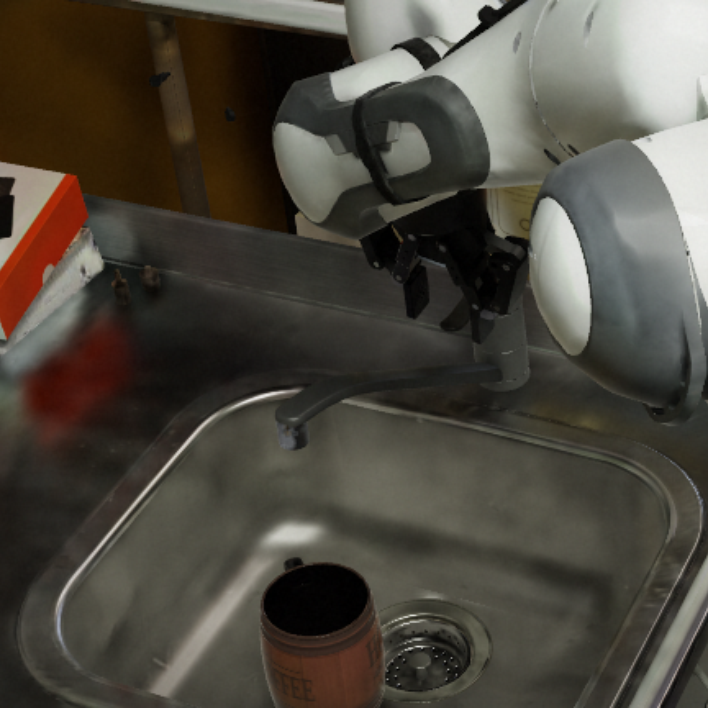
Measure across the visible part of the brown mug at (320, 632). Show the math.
Actual size ≈ 9.3 cm
Edge pixels: (260, 632), (381, 632)
Size in the image = 381 − 260 = 121 px
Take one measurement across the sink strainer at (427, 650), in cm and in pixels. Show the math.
Actual size ≈ 6.1 cm
Edge pixels: (425, 619), (430, 689)
Size in the image = √((430 − 425)² + (689 − 619)²) = 70 px
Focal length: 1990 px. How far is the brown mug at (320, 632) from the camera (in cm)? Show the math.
Distance = focal length × actual size ÷ size in the image = 1990 × 9.3 ÷ 121 = 153.0 cm
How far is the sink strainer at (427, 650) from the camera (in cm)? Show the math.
Distance = focal length × actual size ÷ size in the image = 1990 × 6.1 ÷ 70 = 173.4 cm
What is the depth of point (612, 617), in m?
1.627
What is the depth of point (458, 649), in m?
1.654
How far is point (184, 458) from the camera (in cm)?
162.4
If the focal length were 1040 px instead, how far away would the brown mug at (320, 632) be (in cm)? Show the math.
Distance = focal length × actual size ÷ size in the image = 1040 × 9.3 ÷ 121 = 79.9 cm
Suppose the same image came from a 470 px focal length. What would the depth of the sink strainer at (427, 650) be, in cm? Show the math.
Distance = focal length × actual size ÷ size in the image = 470 × 6.1 ÷ 70 = 41.0 cm
